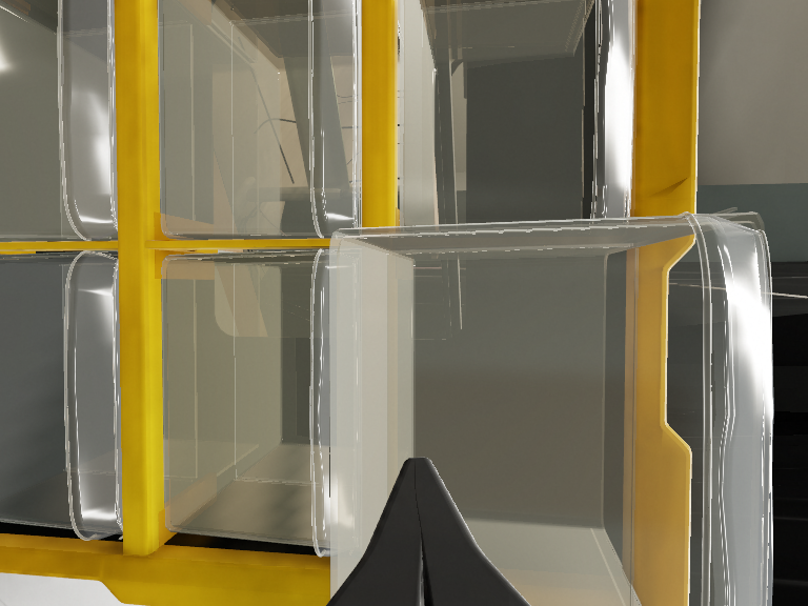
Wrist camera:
Along the approach direction, how far must the gripper still advance to reach the surface at (61, 247)?
12.6 cm

Which is closer to the end-of-arm tool, the surface at (669, 193) or the surface at (665, 3)?
The surface at (669, 193)

Figure out whether the surface at (61, 247) lies left or right of the hand.
Left

